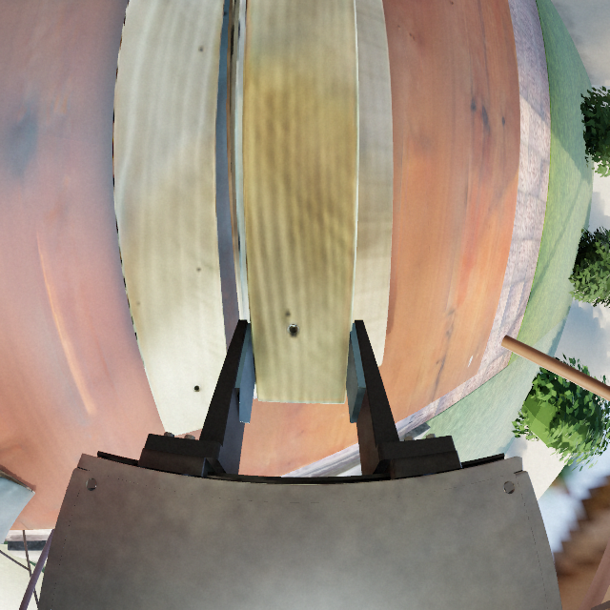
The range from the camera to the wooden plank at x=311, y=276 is 127 mm.
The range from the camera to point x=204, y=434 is 93 mm.
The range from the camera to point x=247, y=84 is 97 mm.
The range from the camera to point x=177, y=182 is 130 mm.
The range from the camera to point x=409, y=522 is 64 mm.
